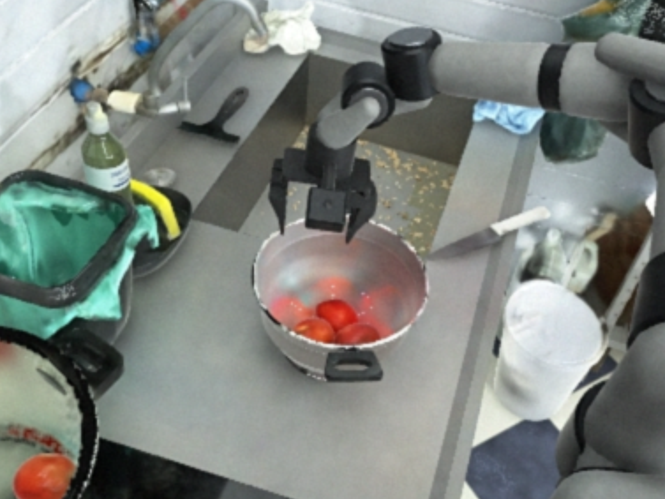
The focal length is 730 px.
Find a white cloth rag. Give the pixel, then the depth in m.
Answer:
(300, 32), 1.635 m

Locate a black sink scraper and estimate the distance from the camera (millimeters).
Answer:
[203, 129], 1398 millimeters

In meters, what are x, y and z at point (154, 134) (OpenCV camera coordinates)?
(-0.312, -0.202, 1.325)

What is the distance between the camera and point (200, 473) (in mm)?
907

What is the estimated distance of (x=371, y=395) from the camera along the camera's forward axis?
1.010 m

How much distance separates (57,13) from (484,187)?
0.778 m

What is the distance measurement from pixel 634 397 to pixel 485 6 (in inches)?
55.16

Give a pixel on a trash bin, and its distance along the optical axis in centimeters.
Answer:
(39,283), 102.1 centimeters

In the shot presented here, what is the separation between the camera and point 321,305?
3.418 feet

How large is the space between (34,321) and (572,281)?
1490mm

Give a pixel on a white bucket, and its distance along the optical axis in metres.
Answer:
(537, 316), 1.894 metres

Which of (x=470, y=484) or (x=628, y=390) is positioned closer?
(x=628, y=390)

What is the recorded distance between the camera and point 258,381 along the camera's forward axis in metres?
1.014

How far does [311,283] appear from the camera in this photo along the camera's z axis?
1097 mm

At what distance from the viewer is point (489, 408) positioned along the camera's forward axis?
2059 mm

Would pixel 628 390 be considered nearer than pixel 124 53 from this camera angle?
Yes

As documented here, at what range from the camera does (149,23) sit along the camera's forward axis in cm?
139.0

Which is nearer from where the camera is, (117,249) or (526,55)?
(526,55)

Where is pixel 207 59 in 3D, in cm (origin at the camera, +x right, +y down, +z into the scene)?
(-24.2, -37.1, 146.1)

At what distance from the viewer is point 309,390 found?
1010 millimetres

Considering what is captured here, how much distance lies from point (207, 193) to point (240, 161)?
0.145 meters
